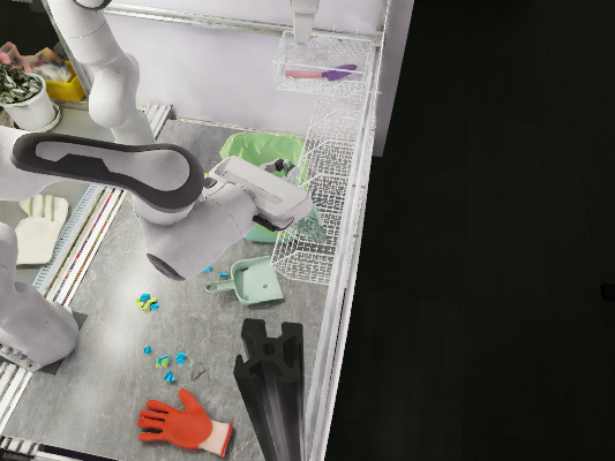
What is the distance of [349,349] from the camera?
206.2cm

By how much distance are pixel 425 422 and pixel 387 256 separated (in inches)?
29.85

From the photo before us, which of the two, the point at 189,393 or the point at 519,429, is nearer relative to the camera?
the point at 189,393

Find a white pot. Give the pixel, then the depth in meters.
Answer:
[22,105], 1.612 meters

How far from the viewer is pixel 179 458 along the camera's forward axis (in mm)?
1119

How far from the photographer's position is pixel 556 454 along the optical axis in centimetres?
182.8

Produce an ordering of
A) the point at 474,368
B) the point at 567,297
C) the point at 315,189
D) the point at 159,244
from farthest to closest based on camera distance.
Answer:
the point at 567,297, the point at 474,368, the point at 315,189, the point at 159,244

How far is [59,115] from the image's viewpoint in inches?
69.36

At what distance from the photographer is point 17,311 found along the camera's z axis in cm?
104.9

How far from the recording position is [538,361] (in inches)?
80.05

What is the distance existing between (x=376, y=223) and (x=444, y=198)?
1.290 ft

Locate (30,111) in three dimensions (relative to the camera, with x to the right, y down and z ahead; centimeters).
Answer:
(-93.7, -40.4, 165.3)

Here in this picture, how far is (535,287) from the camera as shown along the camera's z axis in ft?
7.322

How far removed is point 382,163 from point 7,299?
2030 mm

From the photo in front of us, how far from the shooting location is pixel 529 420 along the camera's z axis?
189.9 cm

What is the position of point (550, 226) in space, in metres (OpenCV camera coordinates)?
(1.199, -0.020, 2.428)

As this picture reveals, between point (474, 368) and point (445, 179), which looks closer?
point (474, 368)

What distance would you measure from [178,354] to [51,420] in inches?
12.75

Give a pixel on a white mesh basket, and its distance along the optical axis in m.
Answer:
(321, 39), 1.428 m

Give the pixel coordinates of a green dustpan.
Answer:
(260,274)
